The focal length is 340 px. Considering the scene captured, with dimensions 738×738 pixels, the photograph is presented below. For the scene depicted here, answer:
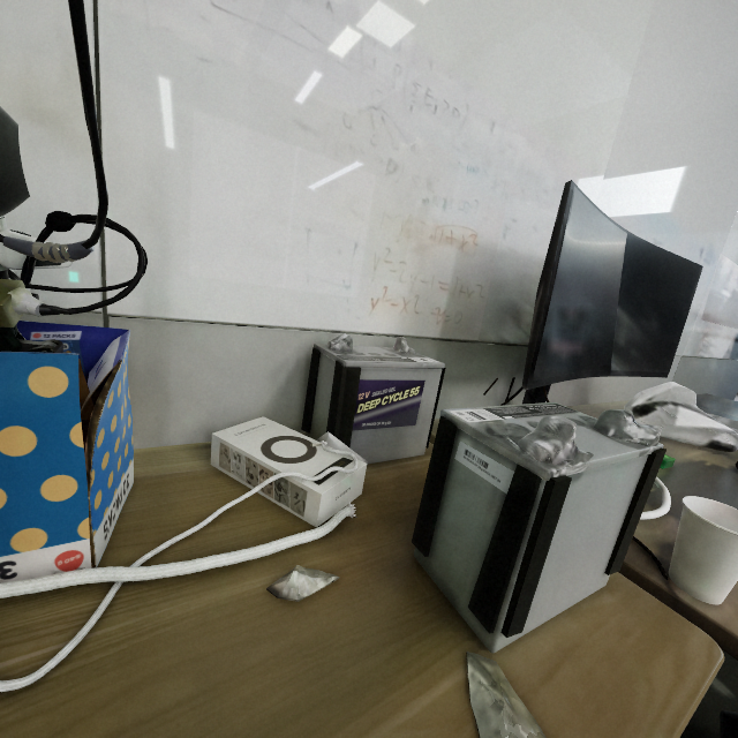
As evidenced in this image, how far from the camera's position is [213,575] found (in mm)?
373

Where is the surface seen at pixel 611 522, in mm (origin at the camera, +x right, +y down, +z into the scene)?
(280, 178, 391)

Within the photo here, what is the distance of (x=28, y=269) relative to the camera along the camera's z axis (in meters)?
0.328

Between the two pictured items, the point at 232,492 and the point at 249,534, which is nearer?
the point at 249,534

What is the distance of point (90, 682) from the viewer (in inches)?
10.48

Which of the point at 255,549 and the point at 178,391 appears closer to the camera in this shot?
the point at 255,549

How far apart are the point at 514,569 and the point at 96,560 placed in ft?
1.396

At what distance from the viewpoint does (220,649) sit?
0.993 feet

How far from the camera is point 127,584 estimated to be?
34.8 centimetres

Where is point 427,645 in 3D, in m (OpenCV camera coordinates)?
(0.058, 0.273, 0.335)

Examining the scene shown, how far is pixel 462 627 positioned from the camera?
14.10 inches

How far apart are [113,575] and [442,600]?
0.347m

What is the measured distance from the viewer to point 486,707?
28.5 centimetres

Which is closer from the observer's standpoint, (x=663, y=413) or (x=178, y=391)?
(x=178, y=391)

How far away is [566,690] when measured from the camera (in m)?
0.314

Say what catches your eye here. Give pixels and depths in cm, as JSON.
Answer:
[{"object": "thin white rope", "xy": [337, 451], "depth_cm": 55.2}, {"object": "white paper cup", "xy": [699, 537], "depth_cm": 43.9}, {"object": "monitor", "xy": [605, 295], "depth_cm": 80.9}, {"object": "grey box", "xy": [552, 502], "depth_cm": 29.0}, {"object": "thick white rope", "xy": [123, 573], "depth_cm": 34.0}]

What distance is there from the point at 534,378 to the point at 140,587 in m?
0.644

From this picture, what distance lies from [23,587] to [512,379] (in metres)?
1.110
